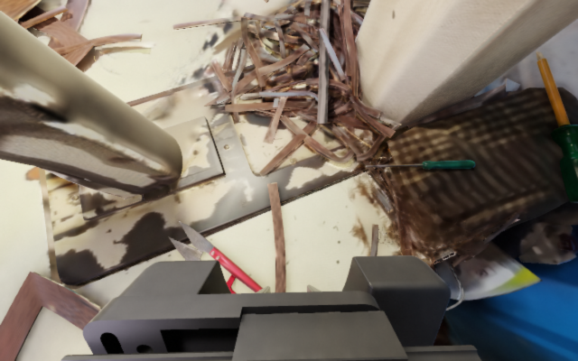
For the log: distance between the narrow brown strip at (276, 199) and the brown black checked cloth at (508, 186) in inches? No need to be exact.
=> 10
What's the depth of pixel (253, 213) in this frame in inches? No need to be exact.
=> 8
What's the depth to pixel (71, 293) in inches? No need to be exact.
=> 7
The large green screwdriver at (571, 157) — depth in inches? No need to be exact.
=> 8
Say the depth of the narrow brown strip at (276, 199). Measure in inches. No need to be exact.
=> 8
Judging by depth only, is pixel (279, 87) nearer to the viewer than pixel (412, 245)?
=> No.
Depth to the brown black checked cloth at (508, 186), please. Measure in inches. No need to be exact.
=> 8
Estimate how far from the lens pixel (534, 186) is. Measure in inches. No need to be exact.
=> 8
